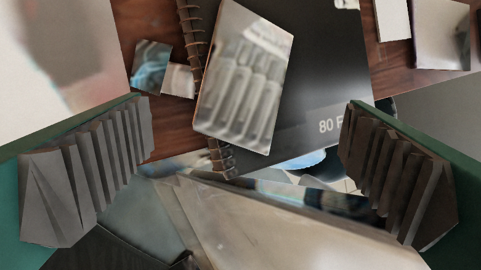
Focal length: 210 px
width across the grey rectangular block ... 57mm
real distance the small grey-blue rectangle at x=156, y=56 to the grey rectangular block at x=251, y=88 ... 72mm
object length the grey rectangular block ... 92mm
